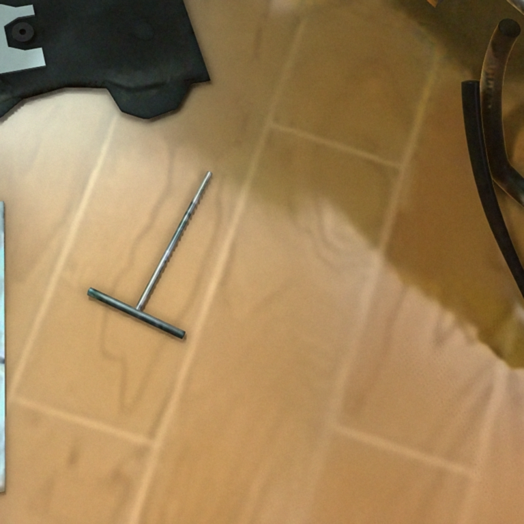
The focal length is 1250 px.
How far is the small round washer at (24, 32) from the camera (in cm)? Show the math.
Physical size ≈ 2.2 cm
Opposite edges: (11, 32), (33, 32)
Apparent size = 33 − 11 = 22 px
Depth = focal length × physical size / apparent size = 1250 × 2.2 / 22 = 125.0 cm
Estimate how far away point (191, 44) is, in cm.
129.7
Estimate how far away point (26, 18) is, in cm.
128.9
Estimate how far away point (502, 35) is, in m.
1.142
